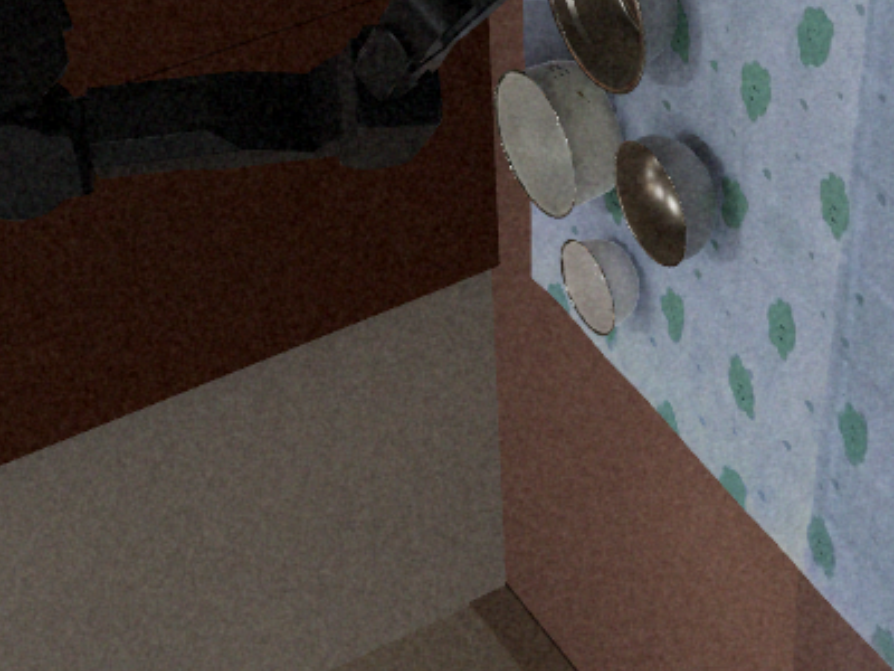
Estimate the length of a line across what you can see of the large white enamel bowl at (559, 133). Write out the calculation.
Physical span ≈ 14.7 cm
Edge pixels: (527, 69), (592, 198)
Apparent span = sqrt((592 - 527)^2 + (198 - 69)^2) = 144 px
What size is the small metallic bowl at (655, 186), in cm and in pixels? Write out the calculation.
Physical span ≈ 12.3 cm
Edge pixels: (647, 136), (688, 259)
Apparent span = sqrt((688 - 647)^2 + (259 - 136)^2) = 130 px
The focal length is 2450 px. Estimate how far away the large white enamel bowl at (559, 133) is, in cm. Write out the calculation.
Distance = focal length * physical span / apparent span = 2450 * 14.7 / 144 = 250.1 cm
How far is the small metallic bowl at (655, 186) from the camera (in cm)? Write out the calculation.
Distance = focal length * physical span / apparent span = 2450 * 12.3 / 130 = 231.8 cm
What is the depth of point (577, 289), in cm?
261.0
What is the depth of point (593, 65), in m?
2.361
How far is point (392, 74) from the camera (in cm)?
231.1
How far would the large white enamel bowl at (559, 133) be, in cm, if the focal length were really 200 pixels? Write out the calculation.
Distance = focal length * physical span / apparent span = 200 * 14.7 / 144 = 20.4 cm
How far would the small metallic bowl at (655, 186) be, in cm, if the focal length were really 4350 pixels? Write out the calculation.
Distance = focal length * physical span / apparent span = 4350 * 12.3 / 130 = 411.6 cm
